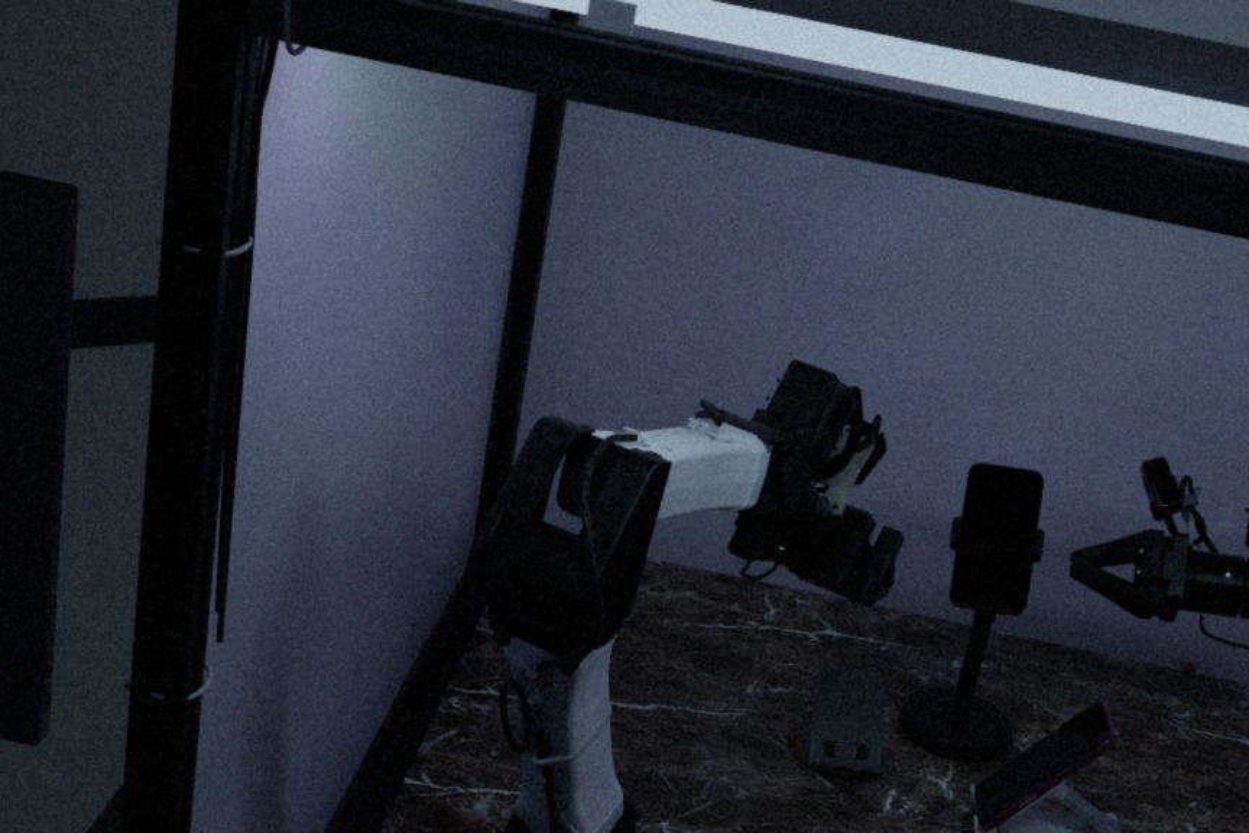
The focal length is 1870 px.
the black phone at x=1006, y=493 real width (meters)	0.07
est. distance the phone at x=1064, y=758 to the tall black phone stand at x=969, y=716 (meters)	0.20
lens-to-black phone at x=1006, y=493 distance (meters)	1.78
